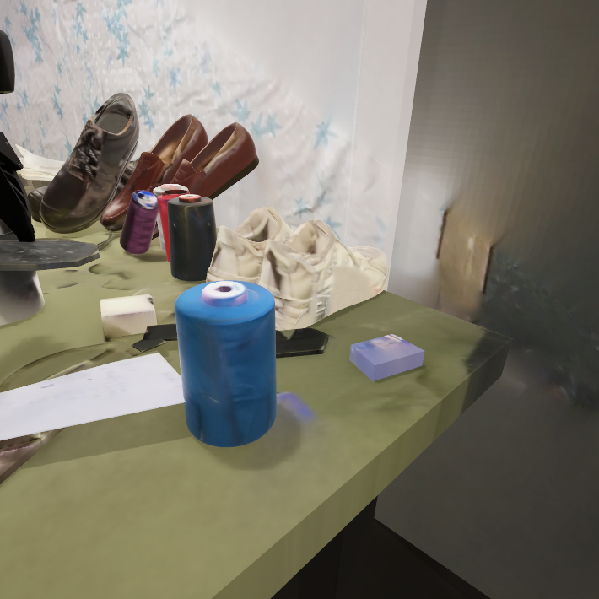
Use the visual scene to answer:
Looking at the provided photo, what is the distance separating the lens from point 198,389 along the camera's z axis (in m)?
0.272

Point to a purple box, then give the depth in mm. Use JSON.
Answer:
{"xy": [375, 360], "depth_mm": 368}

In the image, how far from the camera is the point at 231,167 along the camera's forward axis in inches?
27.79

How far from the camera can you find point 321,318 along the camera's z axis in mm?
472

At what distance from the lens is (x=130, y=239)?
0.630 metres

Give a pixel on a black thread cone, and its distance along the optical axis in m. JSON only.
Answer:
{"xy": [190, 220], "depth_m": 0.531}

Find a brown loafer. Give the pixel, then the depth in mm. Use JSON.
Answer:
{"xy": [208, 175], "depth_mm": 688}

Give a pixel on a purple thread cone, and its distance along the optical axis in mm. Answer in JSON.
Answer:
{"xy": [140, 217], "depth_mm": 600}

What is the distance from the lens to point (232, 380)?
26.6 centimetres

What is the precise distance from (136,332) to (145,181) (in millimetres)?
431

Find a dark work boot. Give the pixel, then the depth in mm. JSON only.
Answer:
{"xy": [100, 170], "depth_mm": 734}

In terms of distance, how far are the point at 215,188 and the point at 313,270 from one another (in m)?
0.348

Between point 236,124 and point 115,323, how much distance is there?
1.496 feet

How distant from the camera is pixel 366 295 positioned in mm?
521

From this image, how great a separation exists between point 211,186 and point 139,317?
34.7cm

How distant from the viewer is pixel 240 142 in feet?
2.305

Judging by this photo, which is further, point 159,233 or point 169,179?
point 169,179

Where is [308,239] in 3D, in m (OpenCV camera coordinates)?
(0.011, -0.077, 0.515)

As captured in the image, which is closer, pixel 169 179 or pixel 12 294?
pixel 12 294

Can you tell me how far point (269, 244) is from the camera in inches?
17.25

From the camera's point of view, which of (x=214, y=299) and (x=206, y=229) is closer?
(x=214, y=299)

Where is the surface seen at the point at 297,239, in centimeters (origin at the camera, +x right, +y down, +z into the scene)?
(-0.3, -7.5, 50.3)
